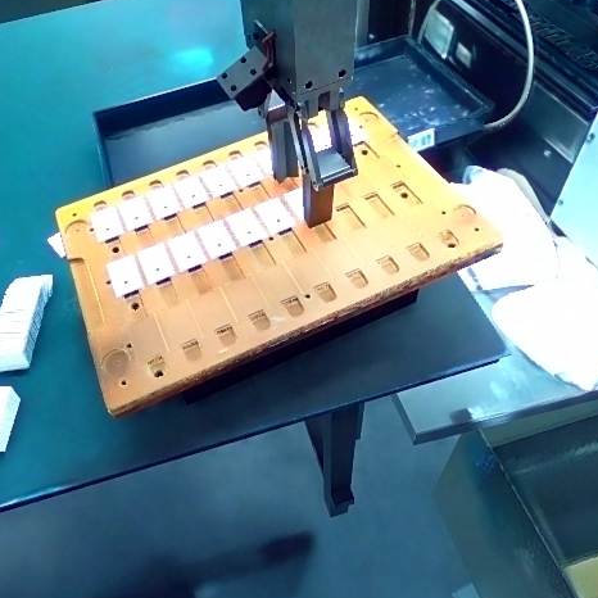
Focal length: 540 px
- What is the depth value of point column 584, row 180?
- 66.4 cm
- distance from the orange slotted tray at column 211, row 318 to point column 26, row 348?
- 21.6 cm
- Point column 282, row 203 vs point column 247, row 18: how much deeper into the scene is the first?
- 11.9 cm
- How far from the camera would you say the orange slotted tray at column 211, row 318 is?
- 40.0 cm
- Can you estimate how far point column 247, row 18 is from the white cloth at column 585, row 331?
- 51.9 cm
